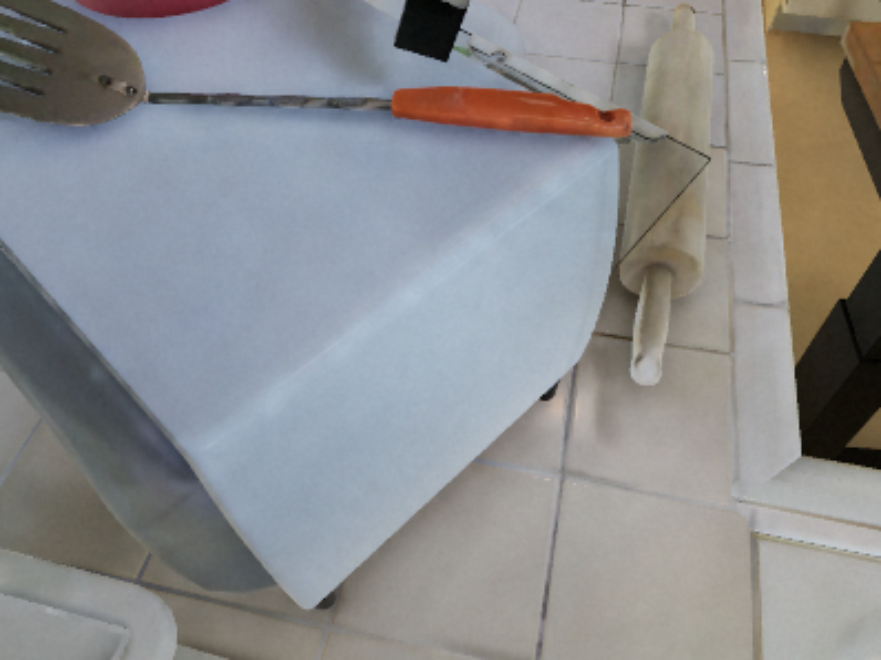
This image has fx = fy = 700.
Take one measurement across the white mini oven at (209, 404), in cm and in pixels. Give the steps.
Actual size ~ 20.3 cm
Edge pixels: (178, 575), (265, 106)
Size in the image = sqrt((265 - 178)**2 + (575 - 106)**2) = 477 px
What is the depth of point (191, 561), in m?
0.285
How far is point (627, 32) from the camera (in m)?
0.721
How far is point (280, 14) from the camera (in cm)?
36.5
